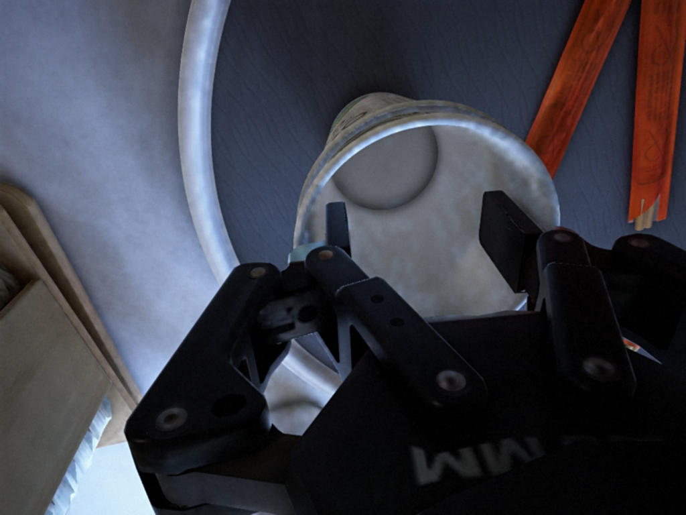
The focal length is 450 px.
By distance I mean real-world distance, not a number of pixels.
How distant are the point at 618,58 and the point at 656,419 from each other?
240 millimetres

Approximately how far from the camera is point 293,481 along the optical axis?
2.85 inches

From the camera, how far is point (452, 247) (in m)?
0.20

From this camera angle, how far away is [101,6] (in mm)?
240

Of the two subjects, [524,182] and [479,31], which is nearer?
[524,182]

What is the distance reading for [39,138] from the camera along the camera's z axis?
0.891 ft

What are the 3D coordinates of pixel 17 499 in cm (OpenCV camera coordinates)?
(-16.7, 12.4, 23.0)

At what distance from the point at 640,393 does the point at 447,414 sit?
3.7cm

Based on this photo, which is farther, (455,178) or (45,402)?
(45,402)

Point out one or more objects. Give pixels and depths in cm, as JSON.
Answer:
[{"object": "chopstick pack", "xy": [659, 117], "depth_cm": 25.5}]

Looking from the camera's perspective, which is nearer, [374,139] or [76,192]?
[374,139]

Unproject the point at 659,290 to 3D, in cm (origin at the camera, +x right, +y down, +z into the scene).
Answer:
(8.8, 0.9, 12.5)

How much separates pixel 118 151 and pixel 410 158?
7.08 inches

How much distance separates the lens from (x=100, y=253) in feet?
1.02

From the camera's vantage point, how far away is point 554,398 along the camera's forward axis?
0.263 ft

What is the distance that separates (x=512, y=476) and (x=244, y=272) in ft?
0.29

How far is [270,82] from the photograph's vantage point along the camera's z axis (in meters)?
0.24

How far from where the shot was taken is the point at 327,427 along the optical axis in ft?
0.26
